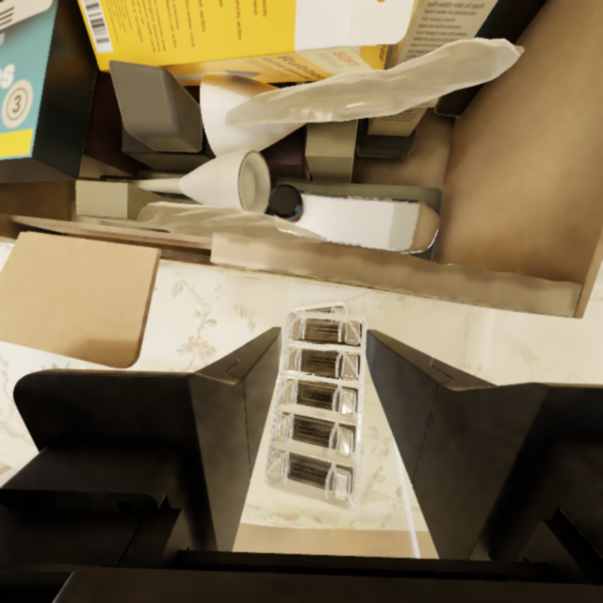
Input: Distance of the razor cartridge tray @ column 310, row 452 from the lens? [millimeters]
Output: The depth is 95 mm.
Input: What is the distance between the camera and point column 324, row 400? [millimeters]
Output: Looks like 104 mm.
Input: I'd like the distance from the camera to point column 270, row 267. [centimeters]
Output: That's 6.5 cm.
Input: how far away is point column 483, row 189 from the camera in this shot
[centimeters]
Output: The depth is 10.3 cm.
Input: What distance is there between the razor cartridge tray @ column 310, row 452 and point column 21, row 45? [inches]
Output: The distance is about 8.7 in.
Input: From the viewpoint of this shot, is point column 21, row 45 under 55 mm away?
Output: No.
